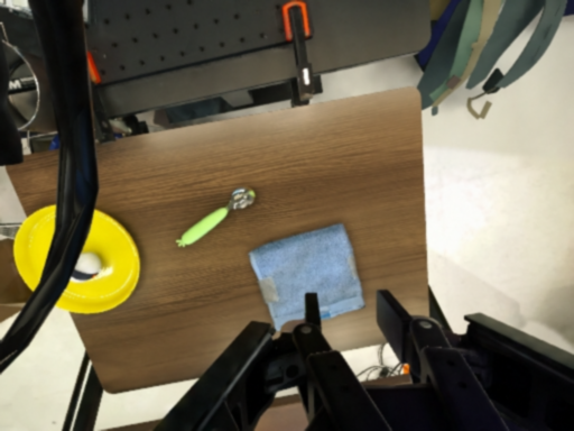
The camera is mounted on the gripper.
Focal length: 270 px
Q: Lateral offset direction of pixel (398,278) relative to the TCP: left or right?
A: Right
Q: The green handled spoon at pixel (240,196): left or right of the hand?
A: Left
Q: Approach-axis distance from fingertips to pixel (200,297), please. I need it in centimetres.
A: Roughly 28.7 centimetres
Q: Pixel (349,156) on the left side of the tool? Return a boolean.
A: False
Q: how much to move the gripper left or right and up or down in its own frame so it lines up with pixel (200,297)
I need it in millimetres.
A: 195 millimetres left and 135 millimetres down
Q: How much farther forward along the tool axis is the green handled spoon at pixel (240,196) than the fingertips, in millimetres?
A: Roughly 270 millimetres
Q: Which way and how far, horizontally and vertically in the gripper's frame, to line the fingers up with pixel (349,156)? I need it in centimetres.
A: 5.4 centimetres right and 10.6 centimetres up
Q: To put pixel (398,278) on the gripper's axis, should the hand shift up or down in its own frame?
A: Down
